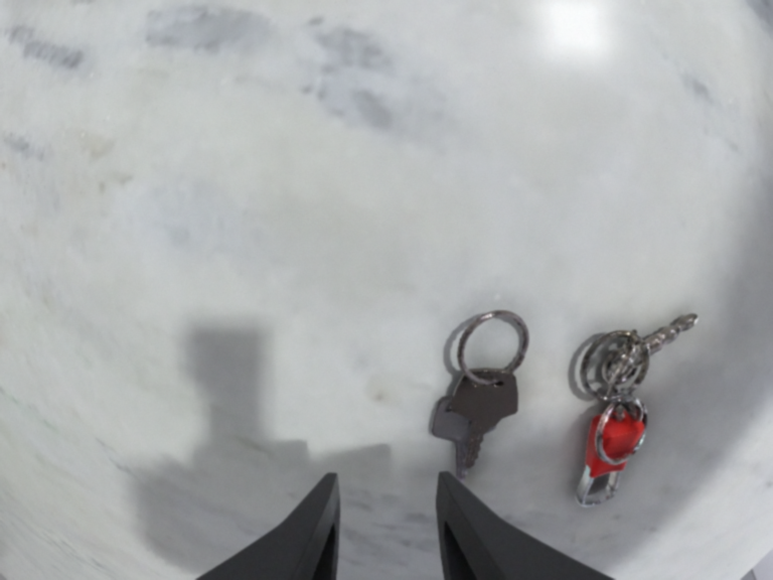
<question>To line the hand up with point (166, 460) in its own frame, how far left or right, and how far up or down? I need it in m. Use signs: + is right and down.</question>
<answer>(-0.110, 0.041)</answer>
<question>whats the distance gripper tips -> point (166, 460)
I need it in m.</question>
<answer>0.127</answer>
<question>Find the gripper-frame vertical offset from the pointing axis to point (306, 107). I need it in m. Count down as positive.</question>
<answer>-0.109</answer>
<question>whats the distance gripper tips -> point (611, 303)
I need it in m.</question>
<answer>0.097</answer>
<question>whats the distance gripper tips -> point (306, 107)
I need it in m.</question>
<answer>0.117</answer>
